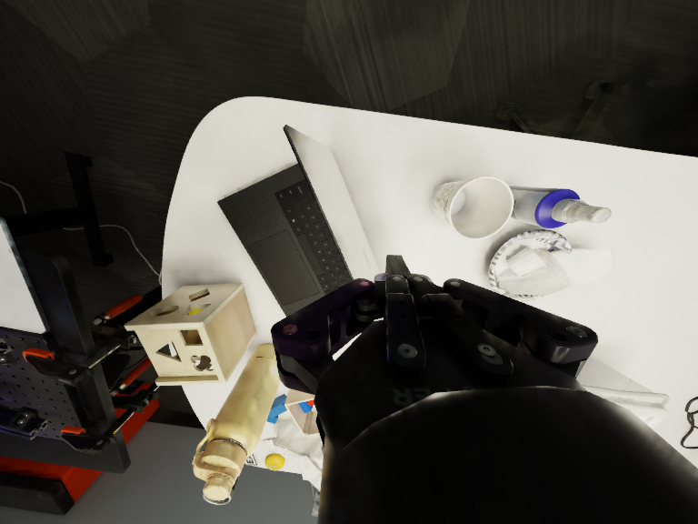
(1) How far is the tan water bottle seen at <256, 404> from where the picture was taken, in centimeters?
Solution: 41.9 centimeters
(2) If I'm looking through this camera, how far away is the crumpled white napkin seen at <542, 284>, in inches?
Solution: 17.3 inches
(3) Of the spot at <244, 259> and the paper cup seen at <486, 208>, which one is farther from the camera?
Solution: The spot at <244, 259>
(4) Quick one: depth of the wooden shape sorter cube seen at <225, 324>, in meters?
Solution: 0.423 meters
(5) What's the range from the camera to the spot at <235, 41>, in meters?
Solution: 0.911 meters
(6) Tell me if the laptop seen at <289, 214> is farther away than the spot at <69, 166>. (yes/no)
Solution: No
